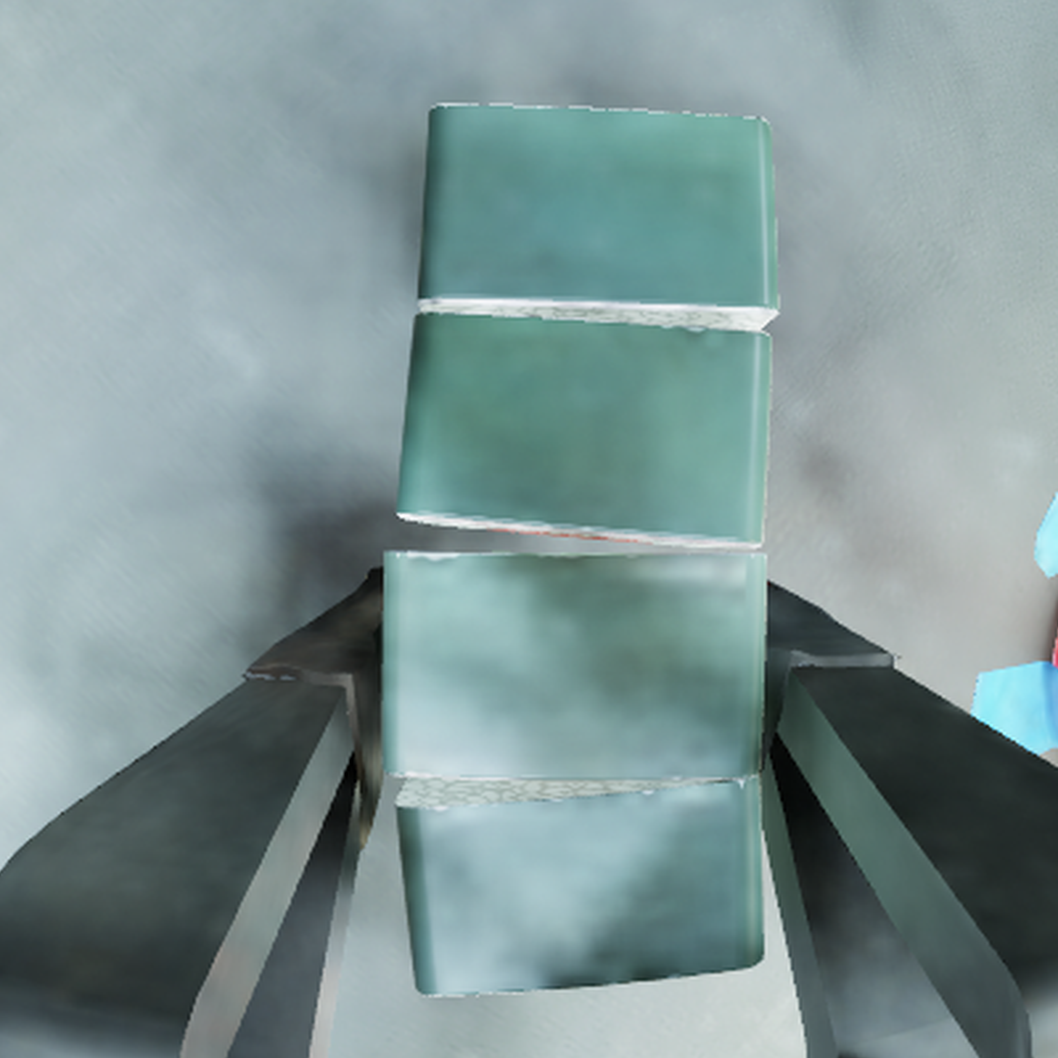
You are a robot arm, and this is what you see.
* **approx. length of the green block at pixel <498, 633> (m):** 0.037
* **the green block at pixel <498, 633> width (real) (m):** 0.022
